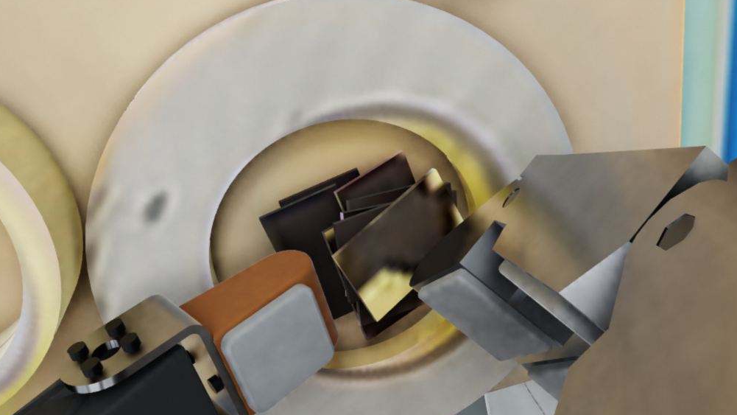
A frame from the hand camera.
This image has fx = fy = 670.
(1) Range to the yellow tape roll at pixel column 26, row 218?
Solution: The yellow tape roll at pixel column 26, row 218 sits about 150 mm away.
(2) Give me the depth of the point at column 734, row 53.
Solution: It's about 211 mm away.
(3) Would the point at column 579, row 177 be farther from the viewpoint than the point at column 244, row 284?
Solution: No
(4) Quick one: depth of the point at column 217, row 65?
Solution: Around 162 mm.
(5) What distance separates the point at column 304, row 5 from the camera?
Solution: Its depth is about 161 mm.
